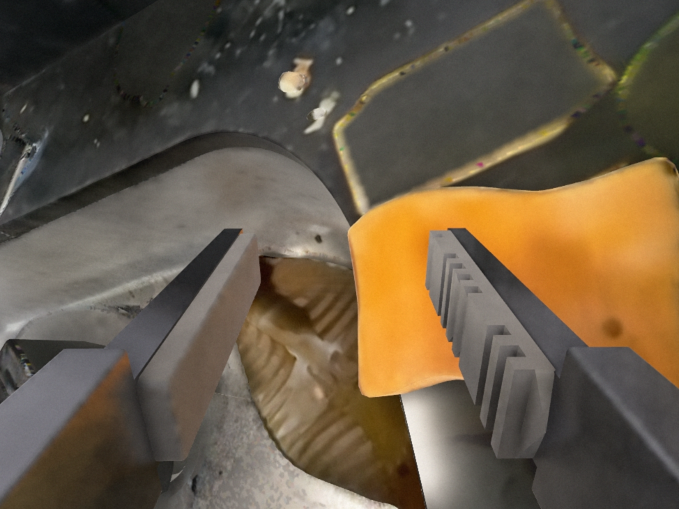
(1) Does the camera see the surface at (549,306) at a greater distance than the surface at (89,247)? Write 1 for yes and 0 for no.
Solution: 0
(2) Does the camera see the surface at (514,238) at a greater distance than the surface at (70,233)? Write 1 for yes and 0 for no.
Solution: 0
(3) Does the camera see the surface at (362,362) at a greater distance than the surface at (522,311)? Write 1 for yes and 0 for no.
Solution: 1
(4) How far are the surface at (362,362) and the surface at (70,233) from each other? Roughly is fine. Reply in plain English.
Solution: I'd say 28 cm.
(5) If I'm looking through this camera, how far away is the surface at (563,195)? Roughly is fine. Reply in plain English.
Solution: Estimated at 14 cm.
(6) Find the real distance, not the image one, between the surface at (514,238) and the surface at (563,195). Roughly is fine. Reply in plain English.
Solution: About 2 cm apart.
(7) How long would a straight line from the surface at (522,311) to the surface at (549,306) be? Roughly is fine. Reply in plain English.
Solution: My estimate is 9 cm.
